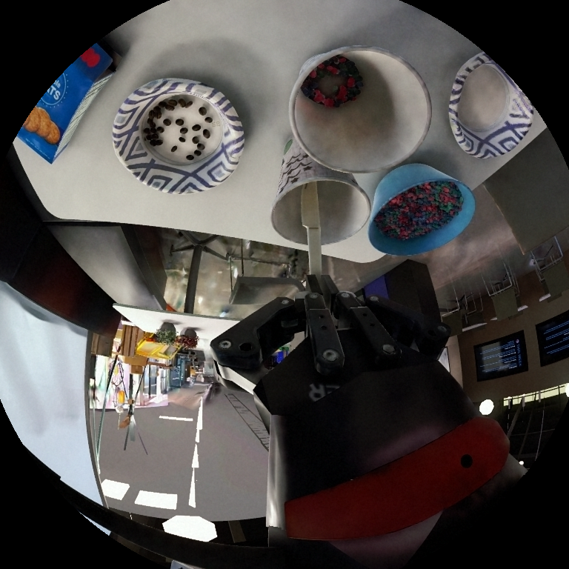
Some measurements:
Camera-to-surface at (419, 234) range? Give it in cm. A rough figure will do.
31

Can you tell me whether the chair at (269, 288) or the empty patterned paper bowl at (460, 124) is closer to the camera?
empty patterned paper bowl

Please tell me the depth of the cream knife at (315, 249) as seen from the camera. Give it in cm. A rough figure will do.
18

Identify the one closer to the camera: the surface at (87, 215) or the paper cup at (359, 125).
paper cup at (359, 125)

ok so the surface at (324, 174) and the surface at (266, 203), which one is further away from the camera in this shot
surface at (266, 203)

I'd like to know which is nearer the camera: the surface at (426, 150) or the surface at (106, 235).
surface at (426, 150)

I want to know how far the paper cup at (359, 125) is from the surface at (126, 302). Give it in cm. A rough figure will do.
202

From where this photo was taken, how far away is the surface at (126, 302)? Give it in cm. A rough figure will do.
150

